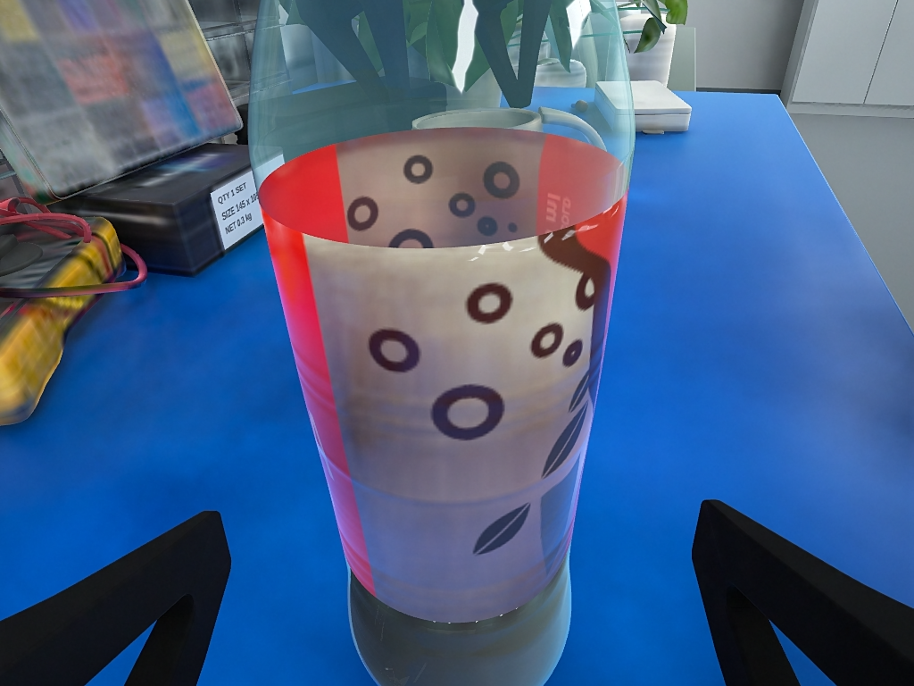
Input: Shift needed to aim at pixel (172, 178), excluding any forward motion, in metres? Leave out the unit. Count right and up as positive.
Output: -0.210, +0.006
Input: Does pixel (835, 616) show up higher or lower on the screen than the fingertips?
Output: lower
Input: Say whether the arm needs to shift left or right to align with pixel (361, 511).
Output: left
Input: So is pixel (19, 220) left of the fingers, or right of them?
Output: left
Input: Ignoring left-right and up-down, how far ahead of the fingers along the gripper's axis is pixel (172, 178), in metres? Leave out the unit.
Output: 0.334
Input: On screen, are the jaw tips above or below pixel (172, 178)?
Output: below
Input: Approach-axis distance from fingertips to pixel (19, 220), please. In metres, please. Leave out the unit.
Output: 0.242
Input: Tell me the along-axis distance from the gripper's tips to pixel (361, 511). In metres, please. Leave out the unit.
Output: 0.006
